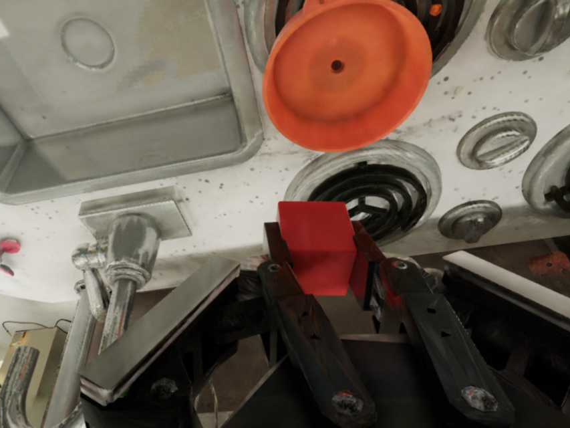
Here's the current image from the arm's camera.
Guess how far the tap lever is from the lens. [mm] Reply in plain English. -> It's about 339 millimeters away.
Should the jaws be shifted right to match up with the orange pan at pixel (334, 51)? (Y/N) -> Y.
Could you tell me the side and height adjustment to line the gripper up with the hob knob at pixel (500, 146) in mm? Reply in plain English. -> Translate 165 millimeters to the right and 13 millimeters up.
